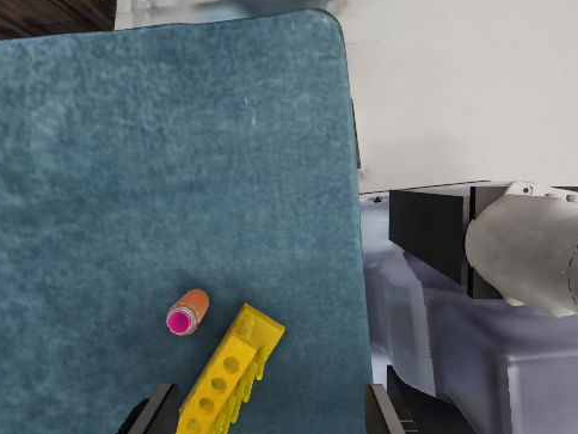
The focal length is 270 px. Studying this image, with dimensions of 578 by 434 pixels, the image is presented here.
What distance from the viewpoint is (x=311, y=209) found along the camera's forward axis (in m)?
0.42

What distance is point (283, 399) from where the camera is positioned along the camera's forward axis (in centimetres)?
46.3

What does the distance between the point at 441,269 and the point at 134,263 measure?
521mm

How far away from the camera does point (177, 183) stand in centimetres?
42.1

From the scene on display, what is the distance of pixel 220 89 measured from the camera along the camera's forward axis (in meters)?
0.40

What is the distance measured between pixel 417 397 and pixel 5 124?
3.266ft

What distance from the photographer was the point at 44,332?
18.10 inches

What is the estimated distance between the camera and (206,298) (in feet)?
1.41

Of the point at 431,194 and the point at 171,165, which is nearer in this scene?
the point at 171,165

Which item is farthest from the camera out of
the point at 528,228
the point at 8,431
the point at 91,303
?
the point at 8,431

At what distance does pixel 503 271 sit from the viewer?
14.30 inches

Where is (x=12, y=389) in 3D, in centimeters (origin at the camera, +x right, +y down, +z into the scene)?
(-45.4, 27.7, 47.4)

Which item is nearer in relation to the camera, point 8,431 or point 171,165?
point 171,165

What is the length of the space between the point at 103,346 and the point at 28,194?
0.892ft

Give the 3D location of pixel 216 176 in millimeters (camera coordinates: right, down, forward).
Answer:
(-113, -68, 417)

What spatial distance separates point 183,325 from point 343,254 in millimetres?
256

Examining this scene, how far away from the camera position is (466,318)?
0.50m
